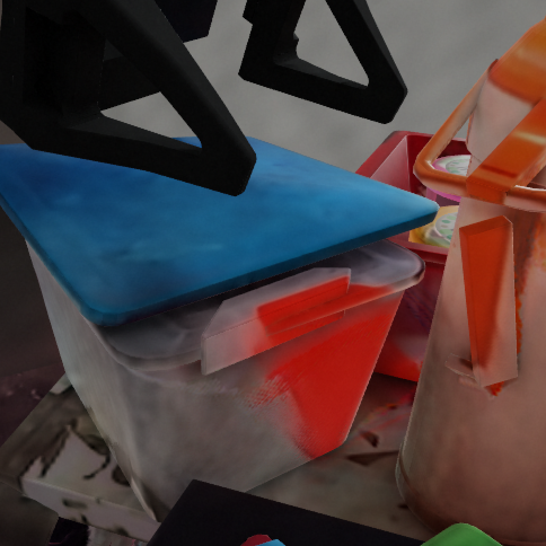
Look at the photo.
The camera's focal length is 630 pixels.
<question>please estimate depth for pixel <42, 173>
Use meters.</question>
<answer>It's 0.428 m away.</answer>
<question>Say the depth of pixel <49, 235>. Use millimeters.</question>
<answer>It's 367 mm away.</answer>
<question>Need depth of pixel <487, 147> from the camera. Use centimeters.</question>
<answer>Somewhere near 31.5 cm.</answer>
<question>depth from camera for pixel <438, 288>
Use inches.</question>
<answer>Estimated at 19.3 in.</answer>
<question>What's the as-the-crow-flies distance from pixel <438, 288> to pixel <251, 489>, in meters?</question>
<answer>Looks like 0.208 m.</answer>
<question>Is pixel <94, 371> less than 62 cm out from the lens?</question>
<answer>yes</answer>
